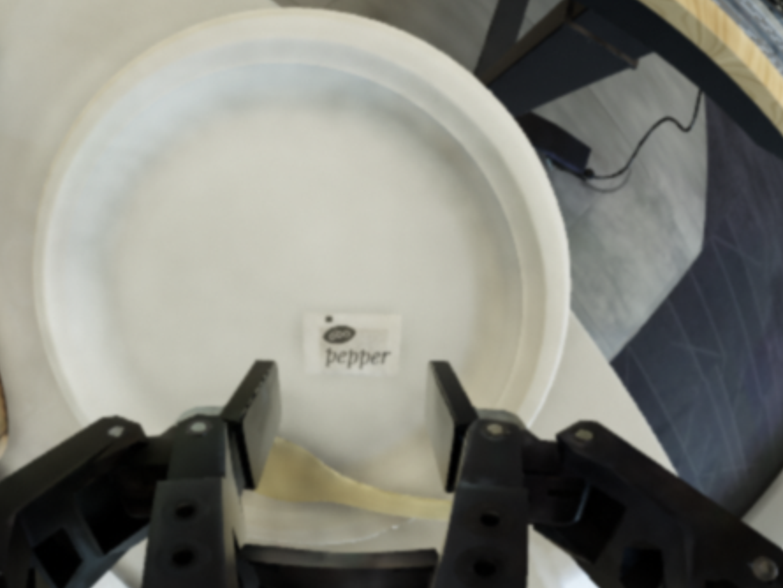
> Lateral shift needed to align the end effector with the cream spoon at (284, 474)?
Left by 33 mm.
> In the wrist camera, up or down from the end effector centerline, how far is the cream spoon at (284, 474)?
Down by 63 mm.
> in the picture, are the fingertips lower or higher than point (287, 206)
Lower.
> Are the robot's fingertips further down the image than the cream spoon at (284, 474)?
No.
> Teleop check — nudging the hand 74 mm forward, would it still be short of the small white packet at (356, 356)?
No.
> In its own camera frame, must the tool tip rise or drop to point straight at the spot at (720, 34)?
Up.
